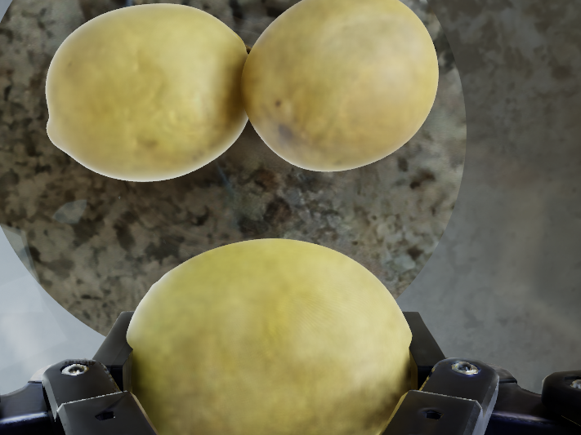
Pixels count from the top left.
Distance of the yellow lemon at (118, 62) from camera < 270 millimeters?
yes
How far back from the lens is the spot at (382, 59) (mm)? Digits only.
208
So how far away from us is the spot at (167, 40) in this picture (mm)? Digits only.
216
